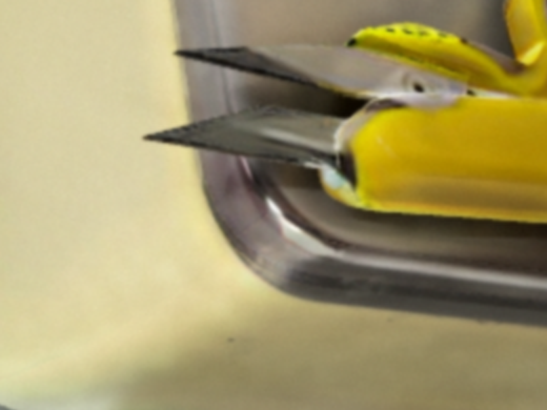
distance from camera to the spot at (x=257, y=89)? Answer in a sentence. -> In camera coordinates, the spot at (x=257, y=89) has a depth of 10.4 inches.
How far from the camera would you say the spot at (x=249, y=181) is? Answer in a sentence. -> The camera sees the spot at (x=249, y=181) at a depth of 10.2 inches.
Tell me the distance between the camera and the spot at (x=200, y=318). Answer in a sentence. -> Along the camera's viewing axis, the spot at (x=200, y=318) is 10.8 inches out.
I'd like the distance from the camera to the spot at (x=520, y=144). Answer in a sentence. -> The camera is separated from the spot at (x=520, y=144) by 10.5 inches.
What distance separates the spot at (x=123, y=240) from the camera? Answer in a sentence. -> Relative to the camera, the spot at (x=123, y=240) sits at a depth of 10.9 inches.
